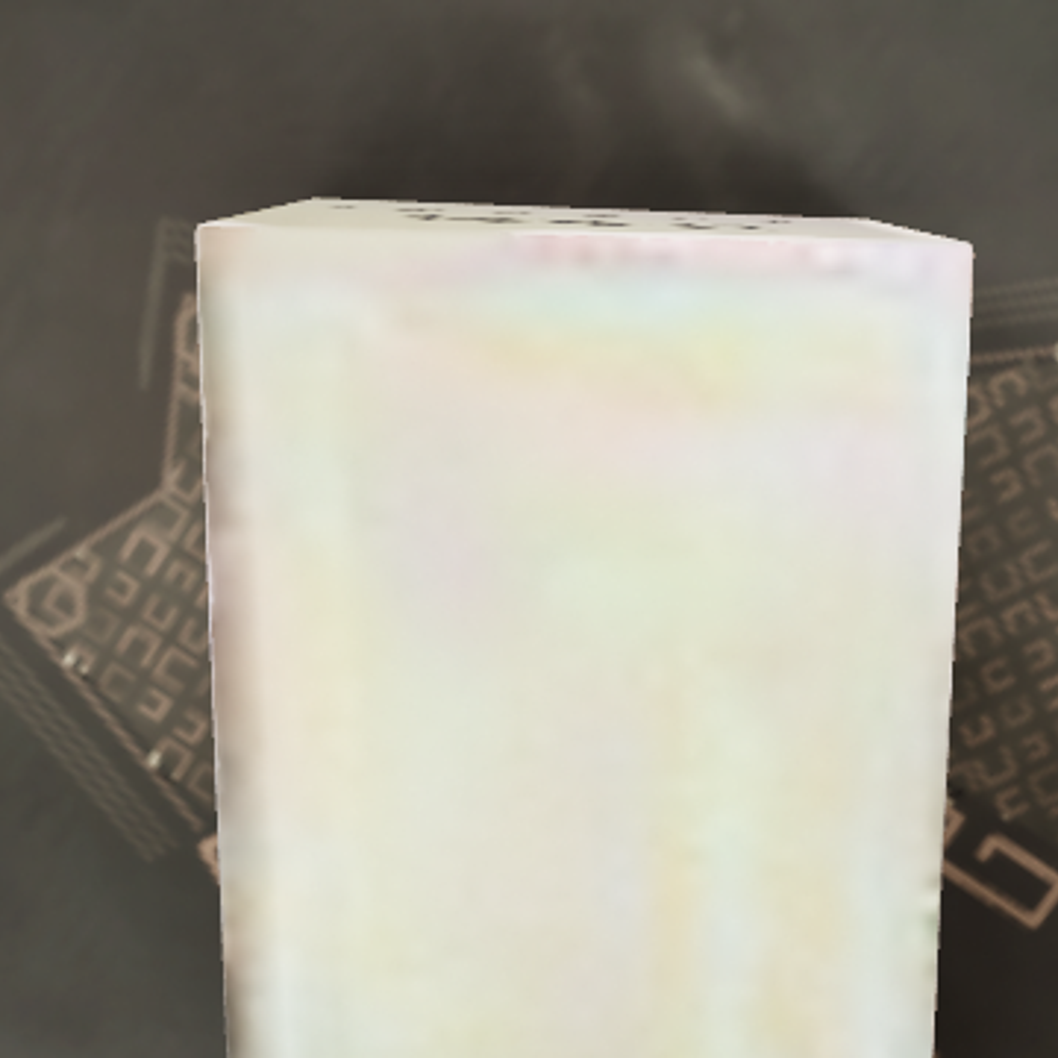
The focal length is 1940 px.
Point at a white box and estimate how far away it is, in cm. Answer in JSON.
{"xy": [692, 665], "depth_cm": 15.3}
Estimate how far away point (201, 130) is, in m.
0.203
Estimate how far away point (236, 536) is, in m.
0.151
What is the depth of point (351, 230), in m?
0.146
